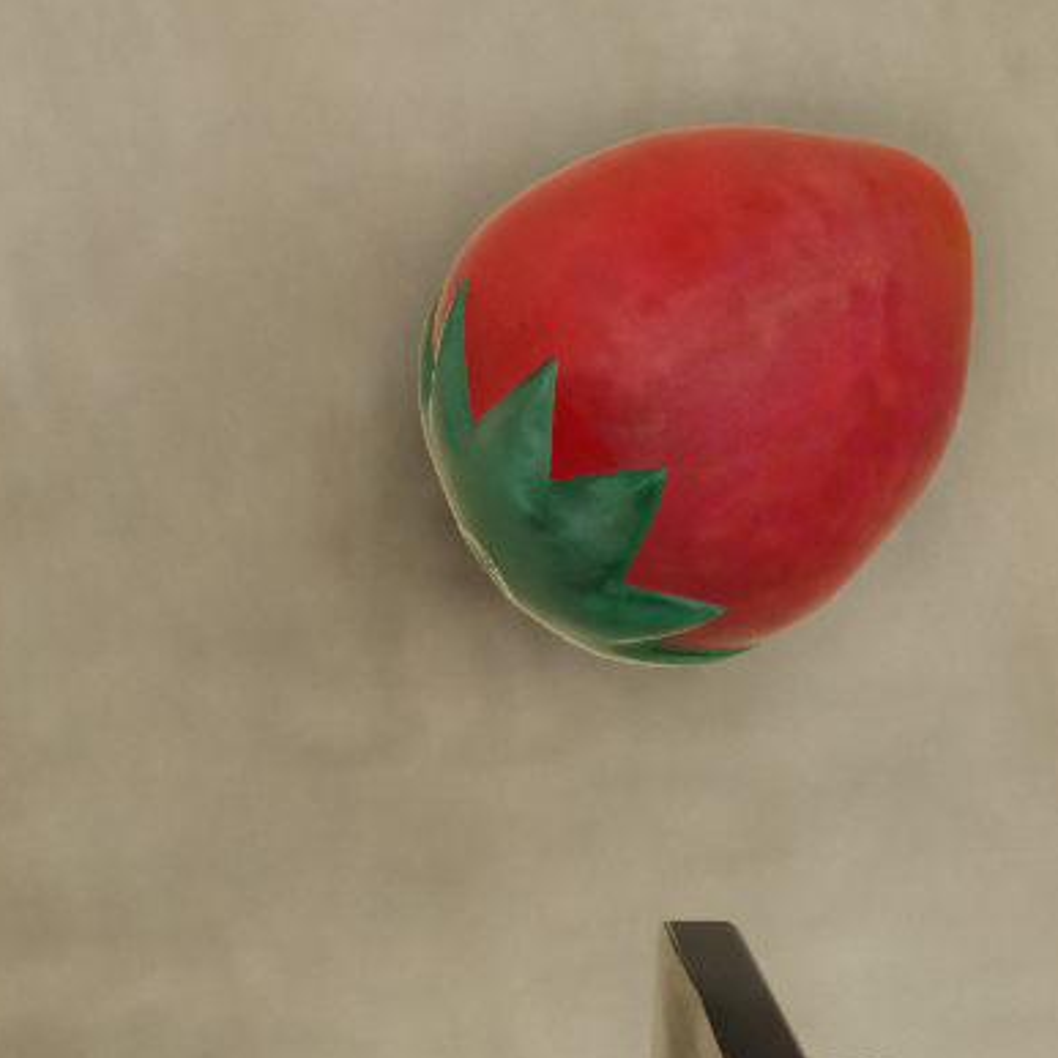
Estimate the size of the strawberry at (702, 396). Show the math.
True size ≈ 4.5 cm
Endpoints: (418, 396), (965, 396)
Size in the image = 965 − 418 = 547 px
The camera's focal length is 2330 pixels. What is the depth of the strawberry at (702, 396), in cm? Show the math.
Depth = focal length × true size / size in the image = 2330 × 4.5 / 547 = 19.2 cm
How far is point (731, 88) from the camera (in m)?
0.216
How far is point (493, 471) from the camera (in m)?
0.190
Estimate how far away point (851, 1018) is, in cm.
24.1
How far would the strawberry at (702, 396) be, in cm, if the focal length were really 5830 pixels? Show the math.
Depth = focal length × true size / size in the image = 5830 × 4.5 / 547 = 48.0 cm
